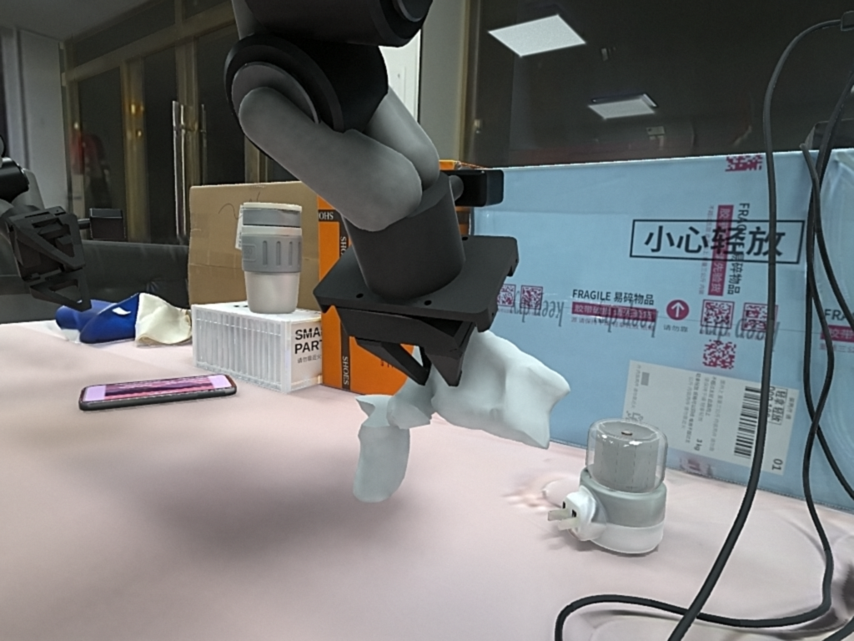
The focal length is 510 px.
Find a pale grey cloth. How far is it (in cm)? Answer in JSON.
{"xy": [495, 385], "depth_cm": 31.1}
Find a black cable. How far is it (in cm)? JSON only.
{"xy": [742, 623], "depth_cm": 26.8}
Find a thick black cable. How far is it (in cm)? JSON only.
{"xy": [689, 617], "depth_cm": 22.6}
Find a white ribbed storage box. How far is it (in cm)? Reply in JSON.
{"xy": [233, 347], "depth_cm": 71.0}
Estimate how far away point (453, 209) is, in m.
0.251
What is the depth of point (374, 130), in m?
0.238
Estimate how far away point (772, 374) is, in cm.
41.6
